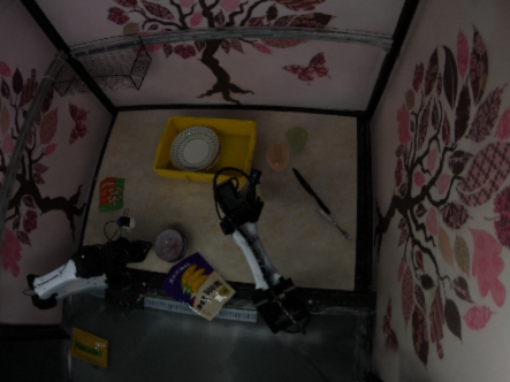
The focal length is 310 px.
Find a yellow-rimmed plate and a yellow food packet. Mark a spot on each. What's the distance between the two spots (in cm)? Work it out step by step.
Yellow-rimmed plate: pixel (200, 142), depth ~ 115.6 cm
Yellow food packet: pixel (84, 351), depth ~ 91.9 cm
Difference across the image ~ 93.3 cm
Depth difference = 115.6 - 91.9 = 23.7 cm
Distance = sqrt(difference across the image**2 + depth difference**2) = sqrt(93.3**2 + 23.7**2) = 96.3 cm
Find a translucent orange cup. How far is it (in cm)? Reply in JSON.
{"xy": [275, 154], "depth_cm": 116.3}
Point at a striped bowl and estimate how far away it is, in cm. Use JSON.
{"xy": [173, 239], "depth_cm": 104.2}
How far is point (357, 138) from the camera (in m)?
1.263
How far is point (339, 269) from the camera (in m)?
1.064
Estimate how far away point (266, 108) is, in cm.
127.6
